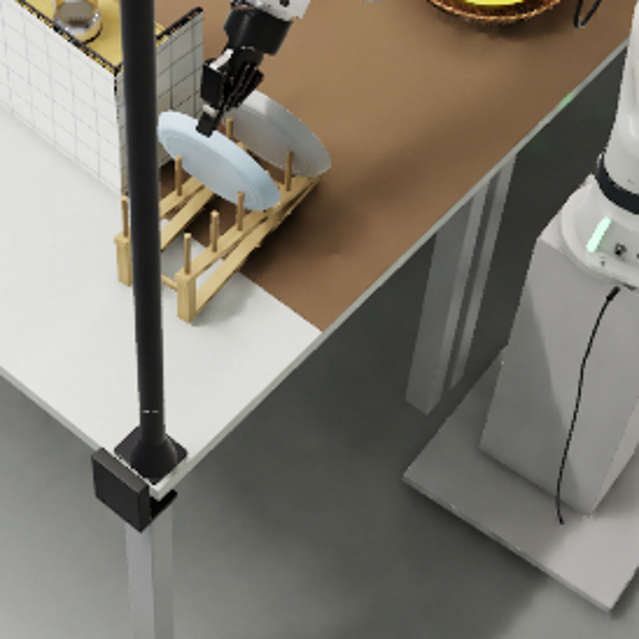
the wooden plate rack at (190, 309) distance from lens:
7.1 feet
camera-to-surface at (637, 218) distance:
7.6 feet
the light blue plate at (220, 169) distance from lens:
6.9 feet
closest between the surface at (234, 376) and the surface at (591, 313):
The surface at (234, 376)
